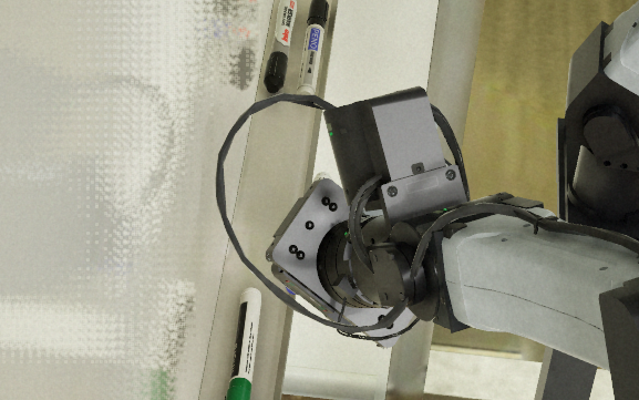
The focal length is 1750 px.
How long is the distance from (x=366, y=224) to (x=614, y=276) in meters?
0.30

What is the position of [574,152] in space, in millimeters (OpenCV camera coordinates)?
(215, -40, 1479)

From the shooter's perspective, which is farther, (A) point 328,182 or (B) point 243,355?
(B) point 243,355

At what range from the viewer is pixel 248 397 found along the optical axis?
125.5 centimetres

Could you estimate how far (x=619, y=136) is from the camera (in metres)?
1.34

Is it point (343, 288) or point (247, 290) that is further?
point (247, 290)

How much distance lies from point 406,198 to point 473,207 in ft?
0.30

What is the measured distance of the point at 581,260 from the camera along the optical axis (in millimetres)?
827

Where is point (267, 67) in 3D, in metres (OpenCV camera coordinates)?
(-0.045, -0.116, 1.526)

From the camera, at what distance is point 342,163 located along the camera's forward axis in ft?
3.37

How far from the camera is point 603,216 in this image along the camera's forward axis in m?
1.42

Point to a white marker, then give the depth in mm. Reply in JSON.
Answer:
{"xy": [289, 6], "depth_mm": 1593}

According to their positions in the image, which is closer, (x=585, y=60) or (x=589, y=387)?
(x=585, y=60)

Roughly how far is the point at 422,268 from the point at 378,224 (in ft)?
0.33

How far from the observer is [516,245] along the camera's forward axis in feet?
2.88

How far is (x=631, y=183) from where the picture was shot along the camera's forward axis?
4.567 feet

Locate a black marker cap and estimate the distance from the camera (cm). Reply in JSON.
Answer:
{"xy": [274, 69], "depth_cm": 151.7}

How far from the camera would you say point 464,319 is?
0.93m

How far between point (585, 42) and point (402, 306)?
0.49 meters
